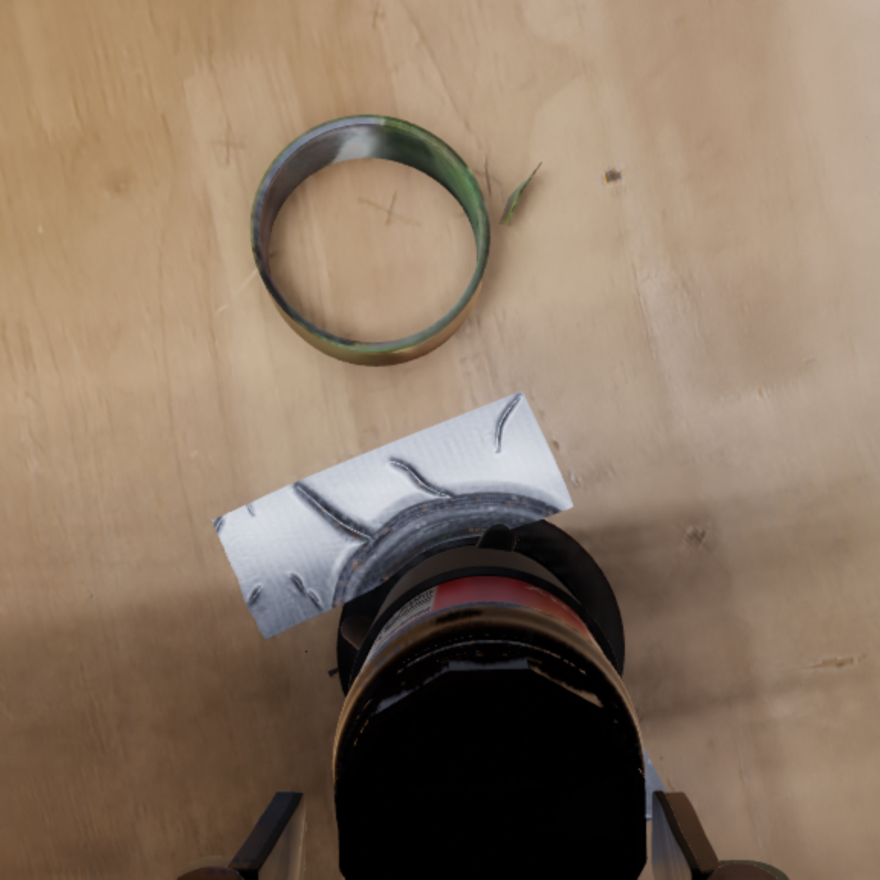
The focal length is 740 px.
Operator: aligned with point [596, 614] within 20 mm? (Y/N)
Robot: N
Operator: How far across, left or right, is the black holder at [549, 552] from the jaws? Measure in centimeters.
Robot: Around 2.5 cm right.
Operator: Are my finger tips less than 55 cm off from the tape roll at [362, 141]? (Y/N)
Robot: Y
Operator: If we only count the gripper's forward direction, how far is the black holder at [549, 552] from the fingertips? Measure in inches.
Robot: About 2.9 in.
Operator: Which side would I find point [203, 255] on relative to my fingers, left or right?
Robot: I'm going with left.
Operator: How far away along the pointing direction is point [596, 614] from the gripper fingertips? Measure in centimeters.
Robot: Something like 7.4 cm.
